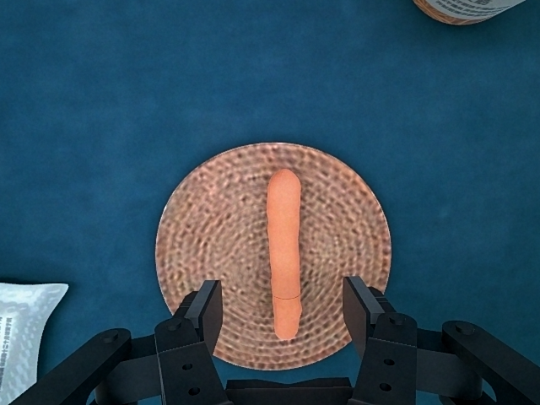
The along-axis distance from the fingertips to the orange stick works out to 5.5 centimetres.
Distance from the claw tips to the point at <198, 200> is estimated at 9.7 centimetres.
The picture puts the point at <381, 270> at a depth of 22.3 centimetres.
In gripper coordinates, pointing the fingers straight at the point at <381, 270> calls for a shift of 6.9 centimetres right and 1.3 centimetres down.
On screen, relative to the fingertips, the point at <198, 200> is higher.
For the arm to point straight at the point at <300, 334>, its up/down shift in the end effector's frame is 6.0 centimetres down.
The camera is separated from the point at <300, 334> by 23.1 centimetres.
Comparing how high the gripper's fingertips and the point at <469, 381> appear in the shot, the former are higher.
